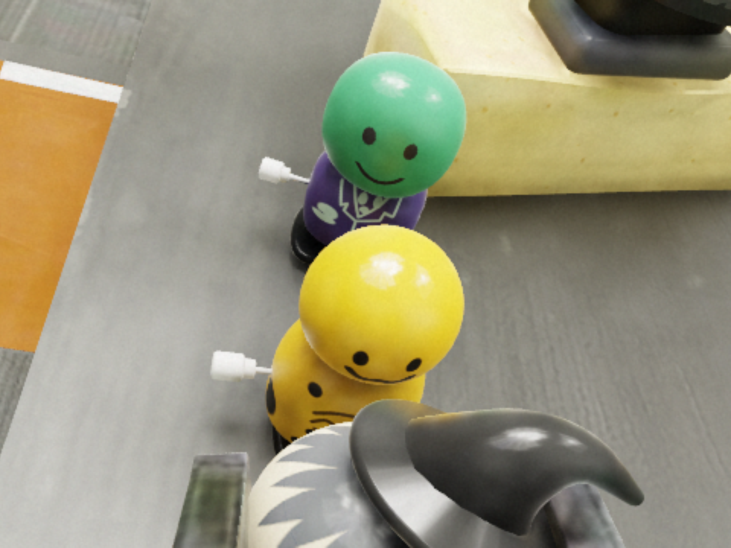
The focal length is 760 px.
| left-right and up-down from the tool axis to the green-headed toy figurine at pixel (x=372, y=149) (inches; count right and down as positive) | 0.2, -0.8 |
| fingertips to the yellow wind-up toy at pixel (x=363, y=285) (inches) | 1.6 |
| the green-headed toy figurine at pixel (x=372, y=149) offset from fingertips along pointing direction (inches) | 3.5 |
